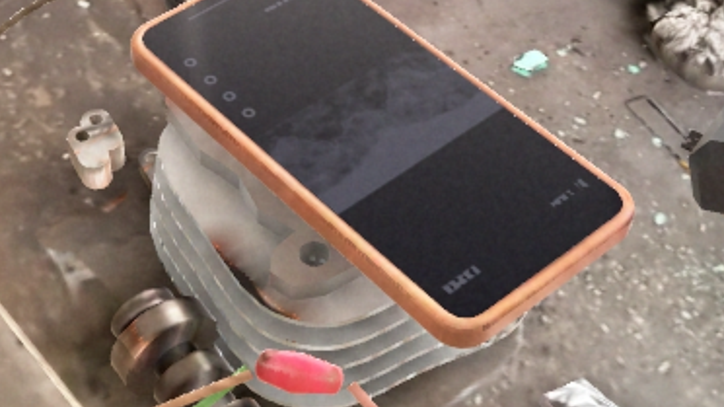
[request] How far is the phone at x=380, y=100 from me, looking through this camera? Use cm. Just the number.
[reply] 44.4
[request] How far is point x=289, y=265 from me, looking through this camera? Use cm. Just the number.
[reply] 44.5
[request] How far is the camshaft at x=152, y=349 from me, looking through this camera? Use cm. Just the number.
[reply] 45.9
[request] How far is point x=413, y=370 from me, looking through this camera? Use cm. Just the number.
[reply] 48.0
